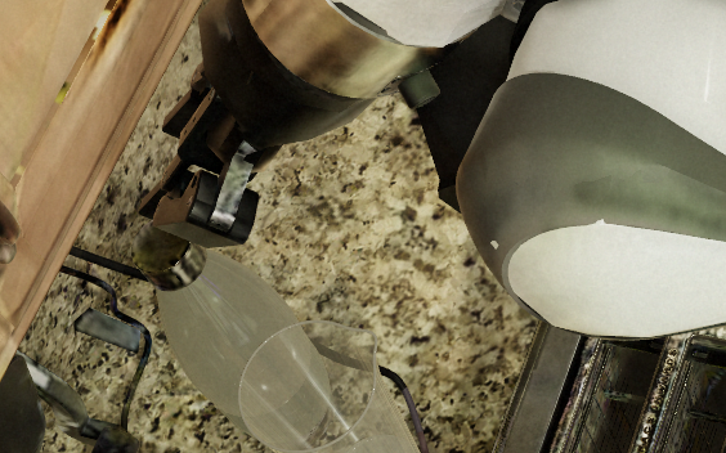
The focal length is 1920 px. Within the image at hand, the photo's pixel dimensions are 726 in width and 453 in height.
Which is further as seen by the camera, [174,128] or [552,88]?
[174,128]

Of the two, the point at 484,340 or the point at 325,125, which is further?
the point at 484,340

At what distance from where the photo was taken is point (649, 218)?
0.58 metres

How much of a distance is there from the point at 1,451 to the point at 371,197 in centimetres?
40.6

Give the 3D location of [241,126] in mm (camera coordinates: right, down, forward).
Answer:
(-48, -39, 757)

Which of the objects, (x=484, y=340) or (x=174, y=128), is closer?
(x=174, y=128)

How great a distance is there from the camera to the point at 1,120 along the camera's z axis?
37.81 inches

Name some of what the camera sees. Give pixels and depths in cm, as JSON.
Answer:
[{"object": "plastic cup", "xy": [303, 386], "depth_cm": 138.9}]

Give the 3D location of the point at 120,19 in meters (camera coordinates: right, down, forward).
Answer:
(-0.129, -0.110, 1.022)

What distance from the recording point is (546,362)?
1.24 meters

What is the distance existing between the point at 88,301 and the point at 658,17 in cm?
104.3

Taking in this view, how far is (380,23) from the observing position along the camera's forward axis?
667 millimetres

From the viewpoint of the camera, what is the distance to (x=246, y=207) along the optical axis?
77.2cm

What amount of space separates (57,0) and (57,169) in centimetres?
8.7

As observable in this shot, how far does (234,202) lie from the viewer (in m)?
0.77

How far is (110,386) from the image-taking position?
5.142ft

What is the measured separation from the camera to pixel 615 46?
600mm

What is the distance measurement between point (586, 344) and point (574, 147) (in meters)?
0.68
